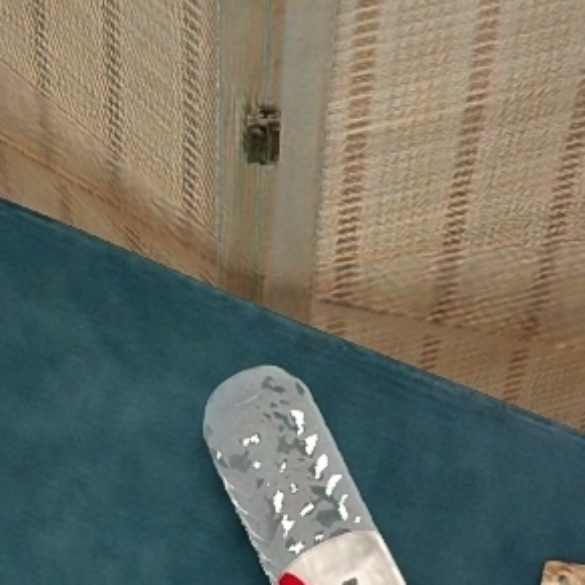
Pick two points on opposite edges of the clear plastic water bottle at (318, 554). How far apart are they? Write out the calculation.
True span ~ 5.9 cm
Opposite edges: (269, 577), (375, 528)
Apparent span = sqrt((375 - 269)**2 + (577 - 528)**2) = 117 px
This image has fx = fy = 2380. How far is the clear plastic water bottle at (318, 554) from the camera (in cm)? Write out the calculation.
Depth = focal length * true span / apparent span = 2380 * 5.9 / 117 = 120.0 cm
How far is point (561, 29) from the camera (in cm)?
120.7
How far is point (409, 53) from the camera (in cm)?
119.2
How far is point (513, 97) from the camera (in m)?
1.25
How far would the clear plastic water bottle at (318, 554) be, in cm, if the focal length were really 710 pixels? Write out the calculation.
Depth = focal length * true span / apparent span = 710 * 5.9 / 117 = 35.8 cm
